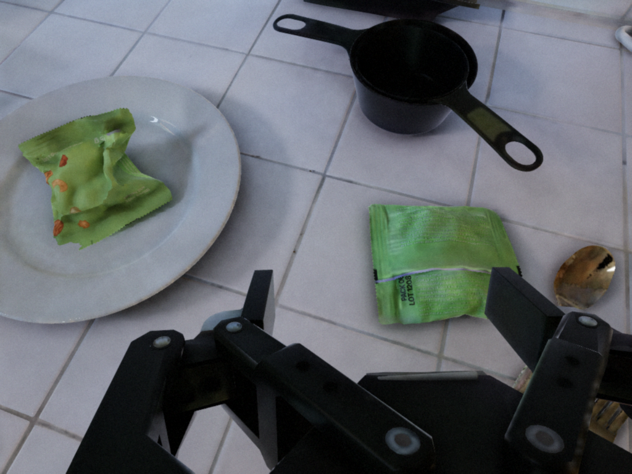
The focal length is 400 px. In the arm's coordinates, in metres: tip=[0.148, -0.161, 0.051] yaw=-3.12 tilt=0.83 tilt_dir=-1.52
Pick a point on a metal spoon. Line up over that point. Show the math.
Metal spoon: pixel (579, 293)
Going straight down, the gripper lands at: (358, 331)
Error right in the image ≈ 0.150 m
Error up in the image ≈ 0.022 m
Image right, in the arm's axes = (cos(yaw), sin(yaw)) = (cos(-3.12), sin(-3.12)) = (-1.000, -0.022)
Image up, in the arm's axes = (-sin(yaw), cos(yaw)) = (0.022, -1.000)
Move = error right · image right + error up · image up = 0.150 · (-1.000, -0.022) + 0.022 · (0.022, -1.000) = (-0.150, -0.025) m
New position = tip + move = (0.148, -0.161) + (-0.150, -0.025) = (-0.002, -0.186) m
Distance to move = √((-0.150)² + (-0.025)²) = 0.152 m
Lined up before the move (within 0.02 m)? 0.152 ≥ 0.02, so no
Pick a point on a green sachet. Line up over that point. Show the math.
Green sachet: pixel (442, 241)
Going straight down, the gripper lands at: (358, 331)
Error right in the image ≈ 0.057 m
Error up in the image ≈ 0.052 m
Image right, in the arm's axes = (cos(yaw), sin(yaw)) = (cos(-3.12), sin(-3.12)) = (-1.000, -0.022)
Image up, in the arm's axes = (-sin(yaw), cos(yaw)) = (0.022, -1.000)
Move = error right · image right + error up · image up = 0.057 · (-1.000, -0.022) + 0.052 · (0.022, -1.000) = (-0.056, -0.053) m
New position = tip + move = (0.148, -0.161) + (-0.056, -0.053) = (0.092, -0.214) m
Distance to move = √((-0.056)² + (-0.053)²) = 0.077 m
Lined up before the move (within 0.02 m)? 0.077 ≥ 0.02, so no
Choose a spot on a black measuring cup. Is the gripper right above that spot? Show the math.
Black measuring cup: pixel (400, 113)
Going straight down, the gripper lands at: (358, 331)
Error right in the image ≈ 0.038 m
Error up in the image ≈ 0.154 m
Image right, in the arm's axes = (cos(yaw), sin(yaw)) = (cos(-3.12), sin(-3.12)) = (-1.000, -0.022)
Image up, in the arm's axes = (-sin(yaw), cos(yaw)) = (0.022, -1.000)
Move = error right · image right + error up · image up = 0.038 · (-1.000, -0.022) + 0.154 · (0.022, -1.000) = (-0.035, -0.155) m
New position = tip + move = (0.148, -0.161) + (-0.035, -0.155) = (0.113, -0.316) m
Distance to move = √((-0.035)² + (-0.155)²) = 0.159 m
Lined up (within 0.02 m)? 0.159 ≥ 0.02, so no
